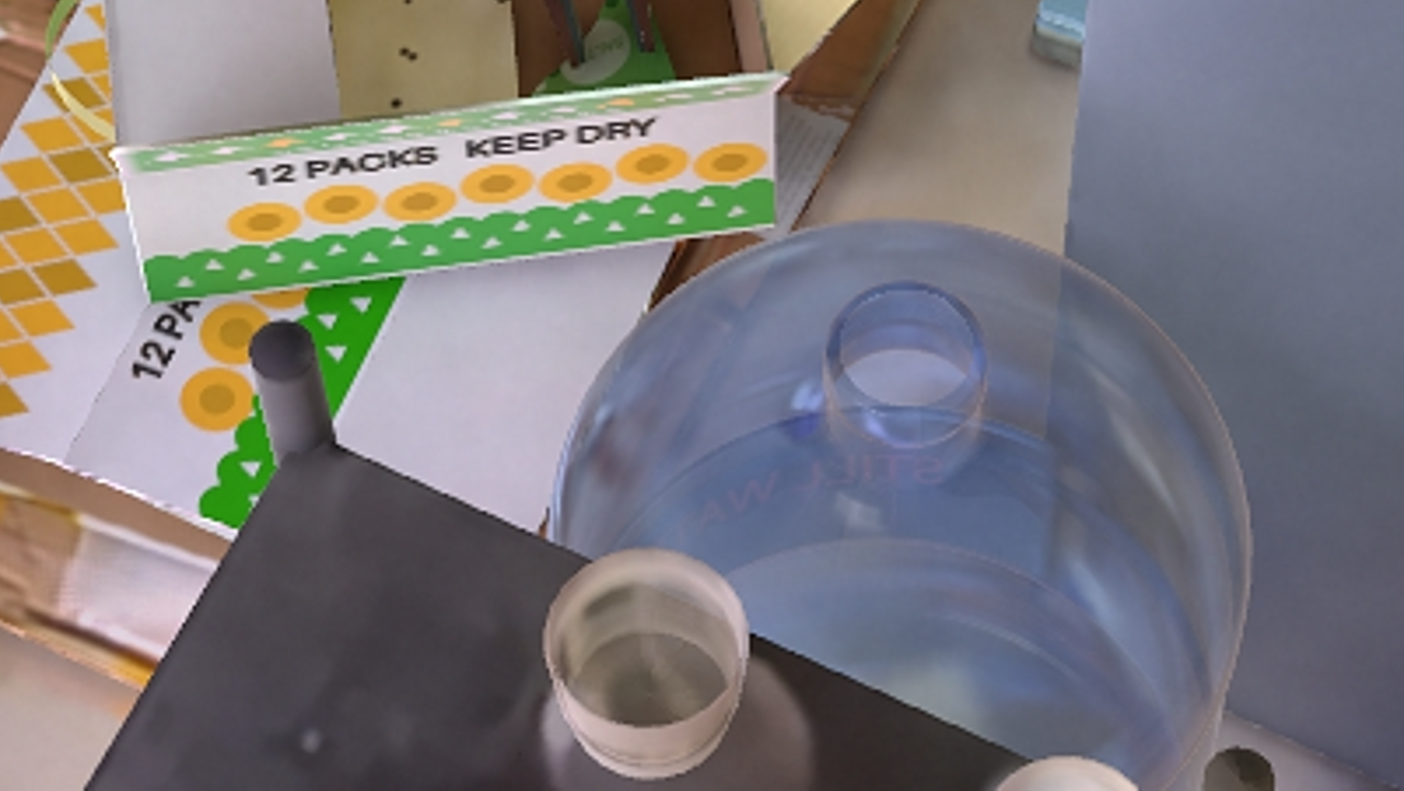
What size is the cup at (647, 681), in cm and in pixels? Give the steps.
Physical size ≈ 8.1 cm
Edge pixels: (647, 546), (647, 776)
Size in the image = 776 − 546 = 230 px
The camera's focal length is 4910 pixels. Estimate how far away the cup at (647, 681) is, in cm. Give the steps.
Distance from the camera = focal length × physical size / size in the image = 4910 × 8.1 / 230 = 172.9 cm
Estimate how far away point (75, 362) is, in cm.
226.0
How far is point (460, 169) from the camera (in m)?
2.207
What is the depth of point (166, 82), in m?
2.203
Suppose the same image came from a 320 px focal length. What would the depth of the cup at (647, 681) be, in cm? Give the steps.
Distance from the camera = focal length × physical size / size in the image = 320 × 8.1 / 230 = 11.3 cm
